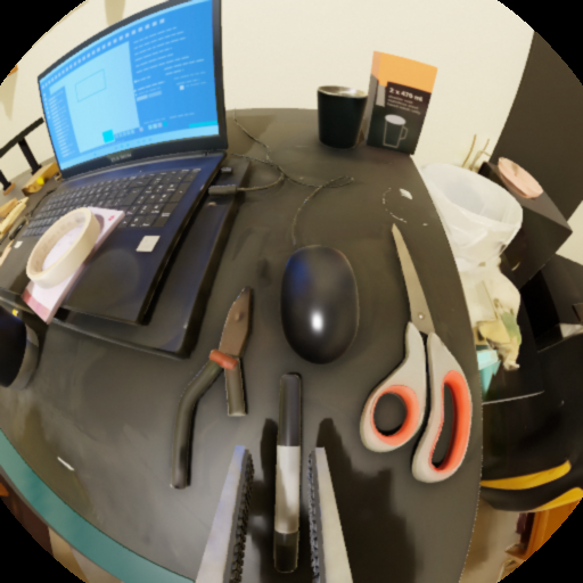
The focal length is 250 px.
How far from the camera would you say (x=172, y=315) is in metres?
0.168

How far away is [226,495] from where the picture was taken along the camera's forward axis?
72 millimetres

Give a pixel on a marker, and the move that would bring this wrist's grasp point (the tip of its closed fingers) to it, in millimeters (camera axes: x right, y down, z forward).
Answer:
(292, 478), offset (6, 25, 15)

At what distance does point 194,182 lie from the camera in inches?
9.29

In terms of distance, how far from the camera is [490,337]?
0.304 metres

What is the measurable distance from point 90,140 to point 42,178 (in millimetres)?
394

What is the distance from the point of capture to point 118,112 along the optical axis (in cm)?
21.9

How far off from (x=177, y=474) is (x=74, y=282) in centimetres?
18.7

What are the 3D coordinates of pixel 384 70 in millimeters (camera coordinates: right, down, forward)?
(134, -321, 235)

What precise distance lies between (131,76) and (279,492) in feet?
1.486

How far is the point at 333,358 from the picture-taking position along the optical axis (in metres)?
0.155

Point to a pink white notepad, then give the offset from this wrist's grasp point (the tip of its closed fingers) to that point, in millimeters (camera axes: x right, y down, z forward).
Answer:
(32, 297), offset (-259, -78, 51)

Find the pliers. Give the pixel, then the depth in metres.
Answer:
[238,338], 0.168 metres

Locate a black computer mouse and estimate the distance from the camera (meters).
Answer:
(322,274), 0.167 meters

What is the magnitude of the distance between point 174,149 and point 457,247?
1.441 ft

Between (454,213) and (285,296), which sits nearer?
(285,296)

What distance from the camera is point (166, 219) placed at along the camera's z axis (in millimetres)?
203

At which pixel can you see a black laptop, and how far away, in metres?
(137, 109), 0.222 metres

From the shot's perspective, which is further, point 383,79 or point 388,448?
point 383,79

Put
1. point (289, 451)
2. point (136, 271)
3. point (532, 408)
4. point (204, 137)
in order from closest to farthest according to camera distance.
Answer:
1. point (289, 451)
2. point (136, 271)
3. point (204, 137)
4. point (532, 408)

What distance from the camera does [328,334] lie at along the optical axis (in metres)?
0.150

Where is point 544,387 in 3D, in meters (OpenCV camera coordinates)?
(0.848, 0.322, 0.460)
